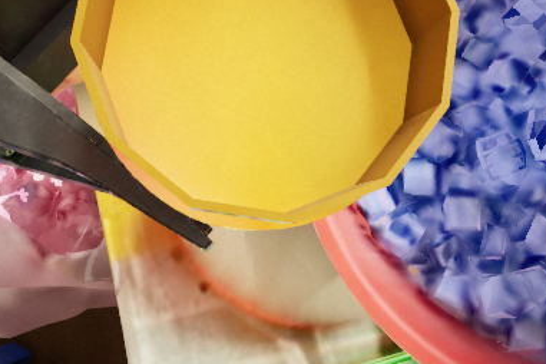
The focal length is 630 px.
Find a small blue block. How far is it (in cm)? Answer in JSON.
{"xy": [482, 148], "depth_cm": 25.2}
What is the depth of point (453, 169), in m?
0.265
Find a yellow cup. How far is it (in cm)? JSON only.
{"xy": [197, 17], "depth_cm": 12.3}
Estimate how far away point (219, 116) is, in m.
0.121
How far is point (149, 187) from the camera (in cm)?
11.8
